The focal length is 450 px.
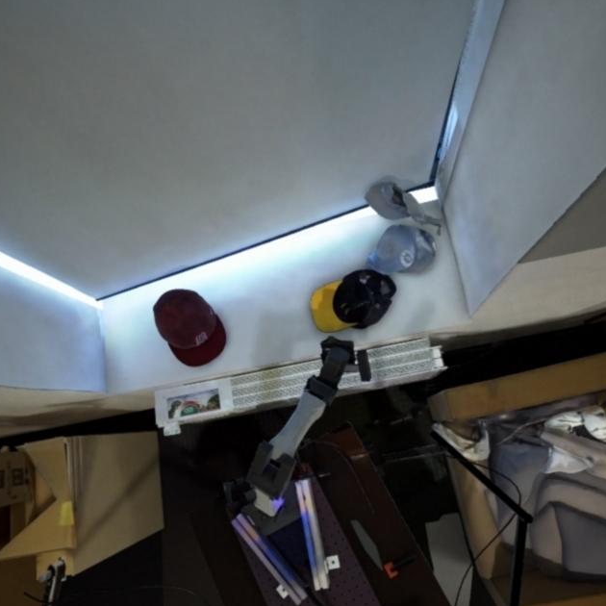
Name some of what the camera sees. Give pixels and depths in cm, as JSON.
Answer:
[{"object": "grey hat", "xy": [391, 208], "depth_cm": 147.7}, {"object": "light blue cap", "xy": [400, 245], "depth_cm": 144.3}, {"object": "black cap", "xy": [333, 313], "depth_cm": 149.2}, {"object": "dark red cap", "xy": [178, 317], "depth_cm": 135.7}]

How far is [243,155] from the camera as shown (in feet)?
3.491

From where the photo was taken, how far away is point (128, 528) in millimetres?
1883

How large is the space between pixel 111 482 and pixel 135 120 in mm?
1514

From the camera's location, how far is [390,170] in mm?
1358

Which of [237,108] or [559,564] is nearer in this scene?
[237,108]

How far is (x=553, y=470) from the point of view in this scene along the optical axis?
4.776 ft

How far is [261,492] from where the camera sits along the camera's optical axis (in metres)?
1.088

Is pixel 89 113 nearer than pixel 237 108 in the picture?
Yes

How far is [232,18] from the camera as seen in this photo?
28.91 inches

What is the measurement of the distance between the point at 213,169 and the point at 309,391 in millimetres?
608

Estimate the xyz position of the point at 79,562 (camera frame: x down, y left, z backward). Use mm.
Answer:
(898, 775, -1558)

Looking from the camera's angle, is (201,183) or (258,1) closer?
(258,1)

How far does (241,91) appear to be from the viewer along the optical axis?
34.76 inches

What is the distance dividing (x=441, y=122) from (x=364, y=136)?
222 mm

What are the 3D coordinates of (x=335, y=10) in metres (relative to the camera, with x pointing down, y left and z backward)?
(-0.501, -0.055, -0.771)

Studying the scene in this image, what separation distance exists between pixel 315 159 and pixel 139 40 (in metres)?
0.535

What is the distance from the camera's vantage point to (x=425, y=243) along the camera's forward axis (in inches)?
58.17
